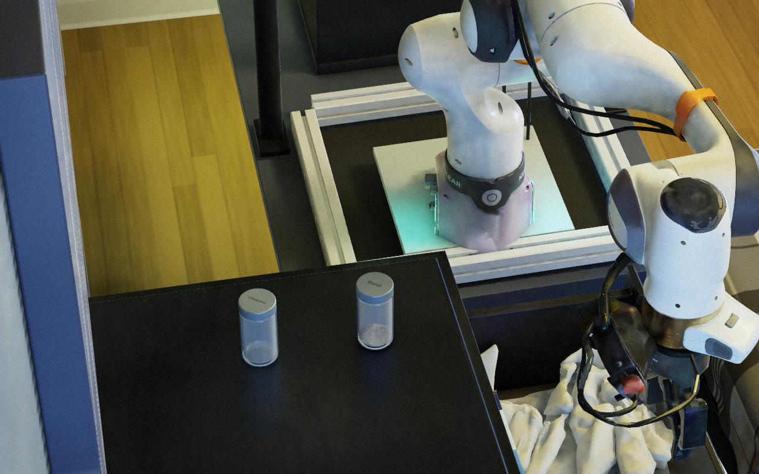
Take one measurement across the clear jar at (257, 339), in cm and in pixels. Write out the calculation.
Physical size ≈ 4.4 cm
Endpoints: (240, 340), (278, 338)
Size in the image = √((278 - 240)² + (340 - 338)²) = 38 px
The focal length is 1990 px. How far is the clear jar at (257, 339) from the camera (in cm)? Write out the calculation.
Depth = focal length × physical size / size in the image = 1990 × 4.4 / 38 = 230.4 cm
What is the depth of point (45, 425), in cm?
154.2
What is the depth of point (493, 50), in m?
2.443
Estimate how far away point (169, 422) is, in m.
2.320
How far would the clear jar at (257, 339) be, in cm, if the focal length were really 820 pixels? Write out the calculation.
Depth = focal length × physical size / size in the image = 820 × 4.4 / 38 = 94.9 cm
